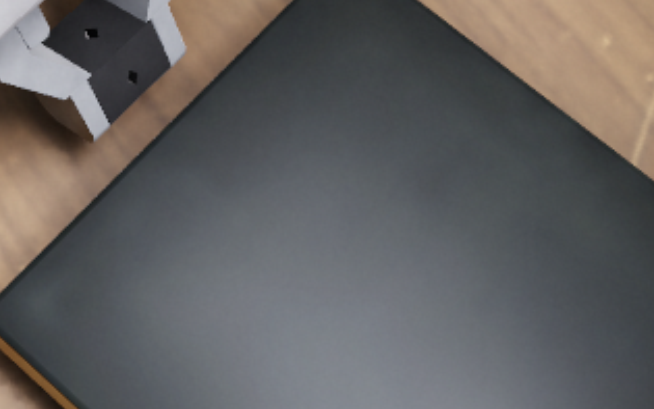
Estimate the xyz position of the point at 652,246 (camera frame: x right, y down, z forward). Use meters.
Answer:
(0.065, 0.008, 0.253)

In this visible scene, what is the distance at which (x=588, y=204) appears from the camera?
255 mm

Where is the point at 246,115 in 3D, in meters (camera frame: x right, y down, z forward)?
(-0.017, -0.018, 0.253)

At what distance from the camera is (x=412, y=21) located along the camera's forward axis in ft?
0.869

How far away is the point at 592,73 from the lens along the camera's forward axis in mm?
289

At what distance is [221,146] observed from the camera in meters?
0.250

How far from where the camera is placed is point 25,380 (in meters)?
0.250

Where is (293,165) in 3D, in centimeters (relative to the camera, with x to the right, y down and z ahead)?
(-0.7, -0.8, 25.1)

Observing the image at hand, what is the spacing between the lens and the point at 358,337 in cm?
24.0

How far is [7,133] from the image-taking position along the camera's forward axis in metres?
0.268

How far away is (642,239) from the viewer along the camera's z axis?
254 mm

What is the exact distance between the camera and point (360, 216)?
0.248 meters
